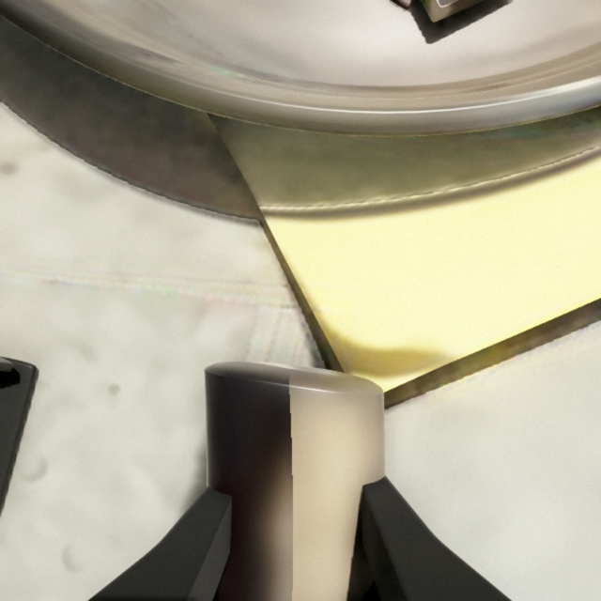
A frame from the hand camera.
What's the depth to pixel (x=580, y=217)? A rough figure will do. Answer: 11 centimeters.
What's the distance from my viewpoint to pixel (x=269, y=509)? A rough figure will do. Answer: 9 centimeters.
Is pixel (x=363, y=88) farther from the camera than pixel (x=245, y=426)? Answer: Yes.
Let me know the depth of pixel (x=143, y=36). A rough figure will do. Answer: 12 centimeters.
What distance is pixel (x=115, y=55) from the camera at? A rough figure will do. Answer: 10 centimeters.
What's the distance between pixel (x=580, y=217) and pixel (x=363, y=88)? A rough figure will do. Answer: 5 centimeters.
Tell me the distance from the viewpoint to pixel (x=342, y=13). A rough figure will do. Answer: 12 centimeters.
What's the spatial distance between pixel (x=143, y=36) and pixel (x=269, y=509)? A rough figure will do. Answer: 10 centimeters.
